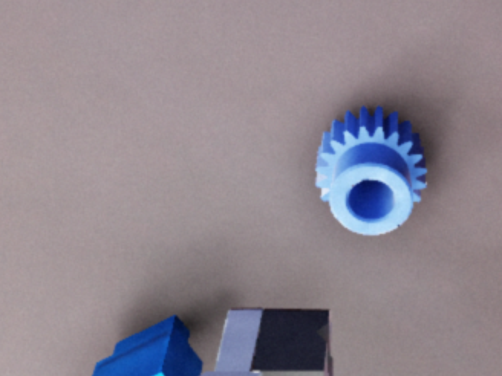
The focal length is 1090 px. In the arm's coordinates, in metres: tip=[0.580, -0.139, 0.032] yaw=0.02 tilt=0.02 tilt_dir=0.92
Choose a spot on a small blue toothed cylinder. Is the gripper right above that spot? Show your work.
Small blue toothed cylinder: pixel (375, 171)
Where the gripper would land: (431, 140)
Gap right in the picture ≈ -0.012 m
Gap up in the picture ≈ 0.003 m
Picture right, in the arm's axes = (cos(yaw), sin(yaw)) = (cos(0.02), sin(0.02)) = (1.000, 0.020)
Picture up, in the arm's axes = (-sin(yaw), cos(yaw)) = (-0.020, 1.000)
Move = gap right · picture right + gap up · picture up = -0.012 · (1.000, 0.020) + 0.003 · (-0.020, 1.000) = (-0.012, 0.003) m
Goal = tip + move = (0.580, -0.139) + (-0.012, 0.003) = (0.568, -0.136) m
Length of the move = √((-0.012)² + 0.003²) = 0.012 m
Lined up (within 0.02 m)? 0.012 < 0.02, so yes
